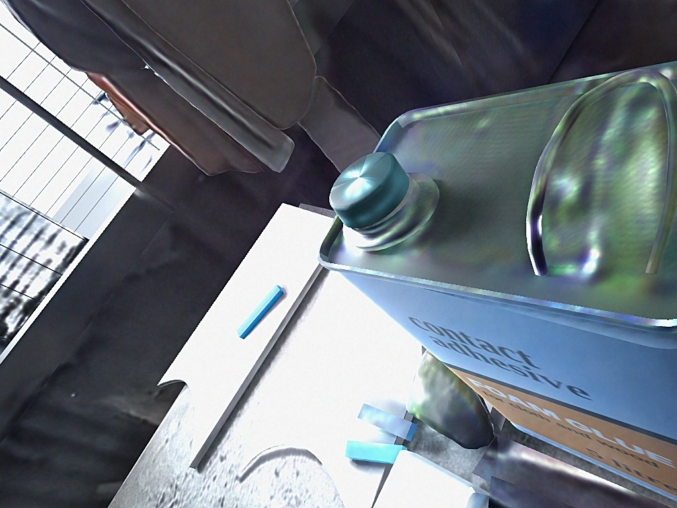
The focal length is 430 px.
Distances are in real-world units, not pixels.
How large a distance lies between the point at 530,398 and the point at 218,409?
1.715 ft

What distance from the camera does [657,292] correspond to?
129mm

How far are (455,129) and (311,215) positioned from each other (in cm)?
58.5

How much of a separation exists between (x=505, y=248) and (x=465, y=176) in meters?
0.050

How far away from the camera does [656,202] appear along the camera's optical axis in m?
0.143

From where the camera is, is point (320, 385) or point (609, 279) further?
point (320, 385)

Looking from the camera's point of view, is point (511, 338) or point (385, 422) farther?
point (385, 422)

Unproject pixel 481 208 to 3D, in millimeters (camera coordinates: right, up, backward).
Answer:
(63, 20, -188)

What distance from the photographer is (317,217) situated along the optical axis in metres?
0.785

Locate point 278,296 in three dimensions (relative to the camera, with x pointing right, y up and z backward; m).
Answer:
(-0.100, -0.072, -0.719)

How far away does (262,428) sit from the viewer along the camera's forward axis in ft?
1.979

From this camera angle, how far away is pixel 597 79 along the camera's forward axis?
0.180 meters

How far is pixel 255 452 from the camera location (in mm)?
588

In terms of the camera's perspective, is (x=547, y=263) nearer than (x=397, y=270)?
Yes

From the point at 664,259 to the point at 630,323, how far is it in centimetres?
2.6

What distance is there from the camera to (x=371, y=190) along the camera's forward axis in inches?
7.66

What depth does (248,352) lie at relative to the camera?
0.694 m
